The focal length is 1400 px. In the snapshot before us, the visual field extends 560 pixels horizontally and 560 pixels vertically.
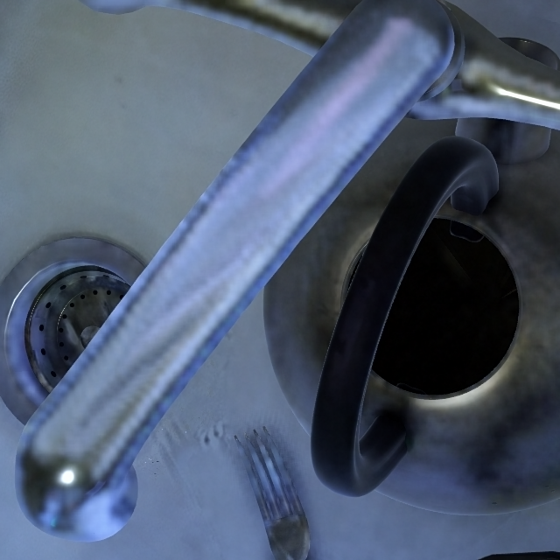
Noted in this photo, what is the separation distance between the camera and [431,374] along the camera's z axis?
2.267 ft

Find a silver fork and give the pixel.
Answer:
(282,542)

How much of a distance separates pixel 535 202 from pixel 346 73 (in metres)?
0.227

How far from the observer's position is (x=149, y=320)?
338mm

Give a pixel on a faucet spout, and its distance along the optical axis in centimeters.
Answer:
(125, 406), 33.5 centimeters

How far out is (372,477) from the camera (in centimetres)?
54.1

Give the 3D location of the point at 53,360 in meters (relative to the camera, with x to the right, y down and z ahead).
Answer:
(-0.129, 0.046, 0.801)

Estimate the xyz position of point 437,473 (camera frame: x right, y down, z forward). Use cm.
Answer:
(6.5, 8.0, 57.9)

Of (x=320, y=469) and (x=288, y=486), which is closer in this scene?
(x=320, y=469)

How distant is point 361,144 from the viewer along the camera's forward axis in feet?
1.133

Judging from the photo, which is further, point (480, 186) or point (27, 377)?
point (27, 377)

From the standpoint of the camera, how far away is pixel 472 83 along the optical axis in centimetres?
36.7

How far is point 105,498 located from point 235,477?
394mm

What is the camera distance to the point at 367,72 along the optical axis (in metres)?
0.348

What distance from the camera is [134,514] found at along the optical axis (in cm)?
74.9

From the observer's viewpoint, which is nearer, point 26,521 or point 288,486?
point 288,486

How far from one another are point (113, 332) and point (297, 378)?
266 millimetres

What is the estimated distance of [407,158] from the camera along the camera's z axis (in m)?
0.578

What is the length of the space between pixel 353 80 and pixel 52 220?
0.446 m
